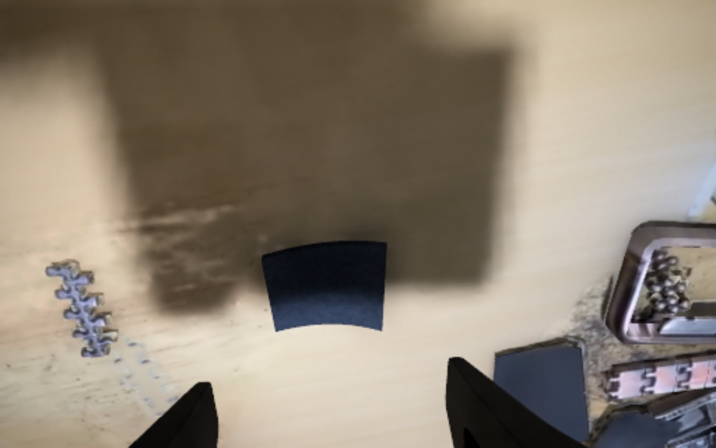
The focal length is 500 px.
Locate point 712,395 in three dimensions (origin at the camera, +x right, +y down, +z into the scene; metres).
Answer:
(0.128, 0.062, 0.180)

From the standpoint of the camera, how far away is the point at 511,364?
16.9 centimetres

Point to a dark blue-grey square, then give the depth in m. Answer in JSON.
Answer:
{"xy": [353, 277], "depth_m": 0.148}

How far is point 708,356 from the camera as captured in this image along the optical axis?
17.6 centimetres

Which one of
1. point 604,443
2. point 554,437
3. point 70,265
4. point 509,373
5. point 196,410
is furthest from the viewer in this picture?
point 604,443

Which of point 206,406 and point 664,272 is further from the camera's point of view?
point 664,272

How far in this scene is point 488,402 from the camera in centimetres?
8.6

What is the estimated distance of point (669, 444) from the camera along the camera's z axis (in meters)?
0.191

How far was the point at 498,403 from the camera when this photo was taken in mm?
85

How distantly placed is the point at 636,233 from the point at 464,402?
90 mm

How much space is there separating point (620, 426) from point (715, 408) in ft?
0.112

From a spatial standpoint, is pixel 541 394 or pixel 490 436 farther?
pixel 541 394

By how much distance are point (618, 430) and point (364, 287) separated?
0.120 m

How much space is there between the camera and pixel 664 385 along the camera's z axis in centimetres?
17.7

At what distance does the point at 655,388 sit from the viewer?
17.7cm

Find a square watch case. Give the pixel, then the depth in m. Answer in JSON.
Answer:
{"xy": [643, 240], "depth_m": 0.148}

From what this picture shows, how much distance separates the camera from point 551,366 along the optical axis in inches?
6.72

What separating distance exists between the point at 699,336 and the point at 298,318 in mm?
132

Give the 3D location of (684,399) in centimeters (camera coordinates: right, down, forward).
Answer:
(12.0, 6.4, 18.2)
